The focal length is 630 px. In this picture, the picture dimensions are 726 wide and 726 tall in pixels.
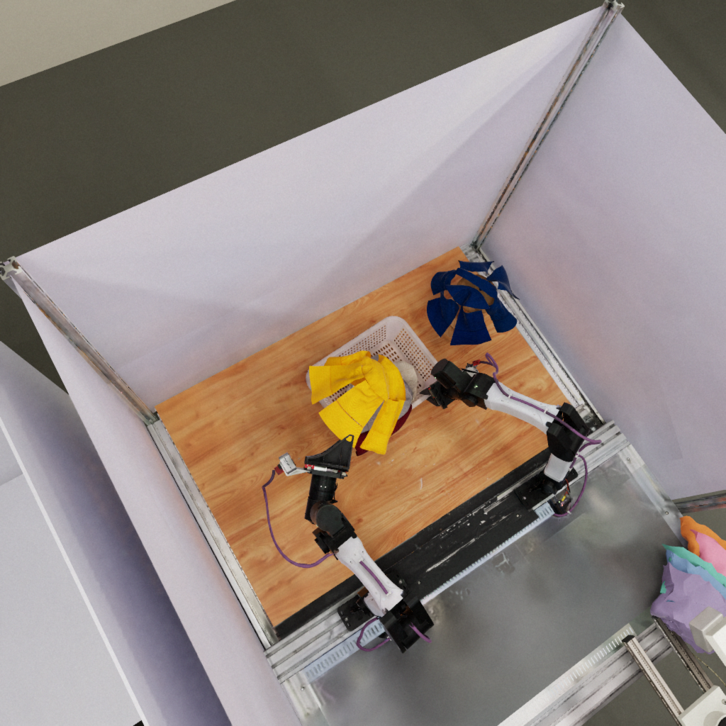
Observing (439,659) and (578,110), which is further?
(439,659)

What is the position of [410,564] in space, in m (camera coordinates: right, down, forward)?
(0.133, 0.568, 1.763)

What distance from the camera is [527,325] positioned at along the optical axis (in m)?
2.09

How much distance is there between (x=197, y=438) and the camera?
5.934 feet

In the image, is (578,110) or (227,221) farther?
(578,110)

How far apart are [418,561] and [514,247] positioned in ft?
3.29

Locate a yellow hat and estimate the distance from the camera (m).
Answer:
(325,381), 1.518 m

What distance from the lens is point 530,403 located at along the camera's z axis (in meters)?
1.53

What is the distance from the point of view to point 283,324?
183.5cm

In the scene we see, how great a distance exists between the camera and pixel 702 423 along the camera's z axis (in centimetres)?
161.9

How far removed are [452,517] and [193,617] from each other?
104.5 centimetres

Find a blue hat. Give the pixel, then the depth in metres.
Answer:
(466, 329), 1.836 metres

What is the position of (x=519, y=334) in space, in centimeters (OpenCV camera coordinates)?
(50.6, -9.3, 202.6)

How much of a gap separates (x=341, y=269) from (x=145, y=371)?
576 millimetres

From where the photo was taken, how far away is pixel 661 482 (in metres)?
1.91

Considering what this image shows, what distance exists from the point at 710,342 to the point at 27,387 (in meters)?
1.45

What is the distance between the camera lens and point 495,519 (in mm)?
1829

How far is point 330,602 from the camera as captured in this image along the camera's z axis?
1.72m

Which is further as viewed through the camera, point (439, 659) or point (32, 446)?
point (439, 659)
